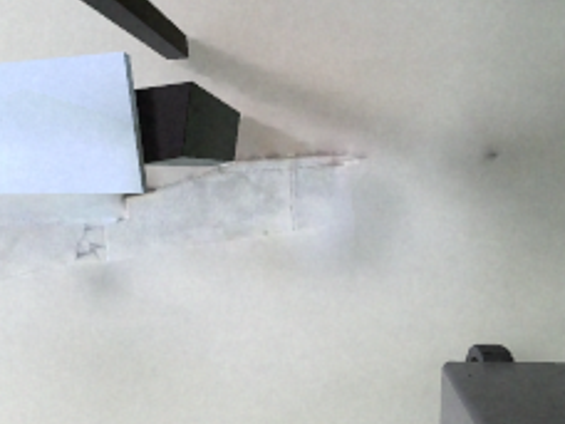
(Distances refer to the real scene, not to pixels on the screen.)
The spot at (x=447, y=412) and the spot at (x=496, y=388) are 8.3 centimeters apart.
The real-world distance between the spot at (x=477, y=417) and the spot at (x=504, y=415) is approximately 2.7 centimeters.
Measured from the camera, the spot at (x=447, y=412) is 67.9 centimeters away.
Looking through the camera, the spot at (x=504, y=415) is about 55.1 centimeters away.
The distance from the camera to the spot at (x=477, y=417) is 55.5 centimeters.
